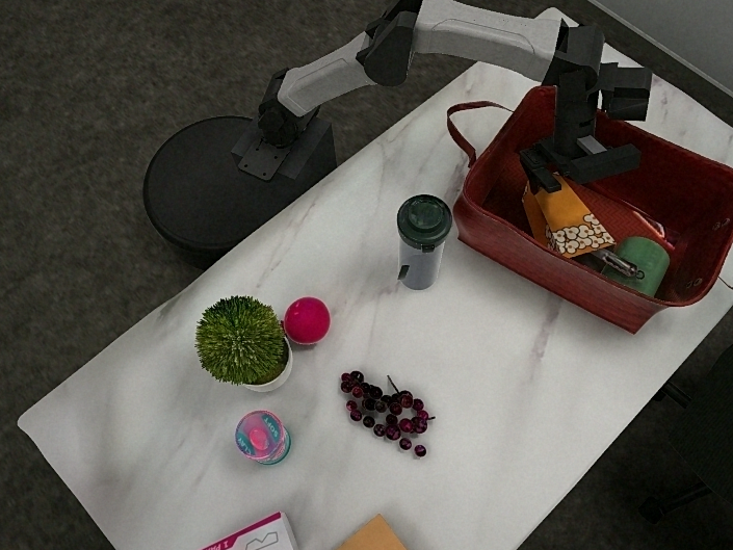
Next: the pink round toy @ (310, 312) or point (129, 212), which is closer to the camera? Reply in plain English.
The pink round toy @ (310, 312) sits closer.
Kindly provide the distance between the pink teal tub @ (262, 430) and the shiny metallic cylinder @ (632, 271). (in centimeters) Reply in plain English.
I get 59.1 cm.
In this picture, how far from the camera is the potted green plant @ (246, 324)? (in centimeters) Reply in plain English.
Approximately 83.4 cm.
